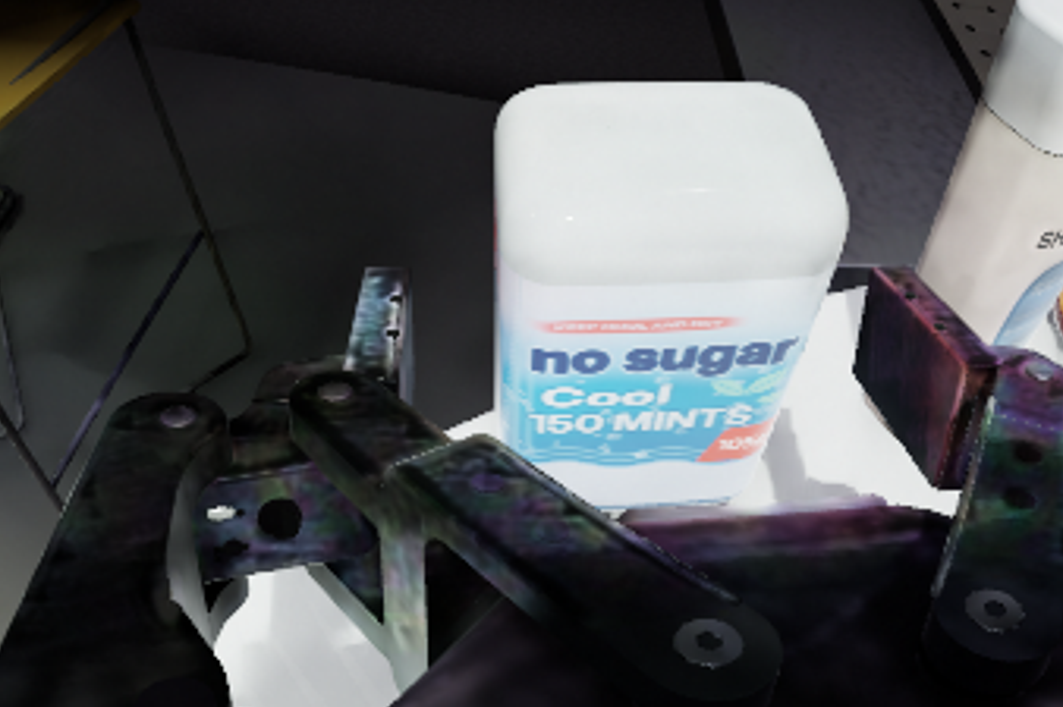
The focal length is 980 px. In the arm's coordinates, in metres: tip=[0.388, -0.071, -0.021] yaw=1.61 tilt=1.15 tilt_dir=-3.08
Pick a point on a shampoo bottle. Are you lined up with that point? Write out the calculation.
Shampoo bottle: at (992, 281)
Where the gripper would land if it went straight down: (604, 479)
Error right in the image ≈ 0.078 m
Error up in the image ≈ 0.009 m
Image right, in the arm's axes = (cos(yaw), sin(yaw)) = (cos(1.61), sin(1.61)) = (-0.039, 0.999)
Image up, in the arm's axes = (-sin(yaw), cos(yaw)) = (-0.999, -0.039)
Move = error right × image right + error up × image up = 0.078 × (-0.039, 0.999) + 0.009 × (-0.999, -0.039) = (-0.012, 0.078) m
Target = tip + move = (0.388, -0.071) + (-0.012, 0.078) = (0.376, 0.007) m
Length of the move = √((-0.012)² + 0.078²) = 0.079 m
Lined up (within 0.02 m)? 0.079 ≥ 0.02, so no
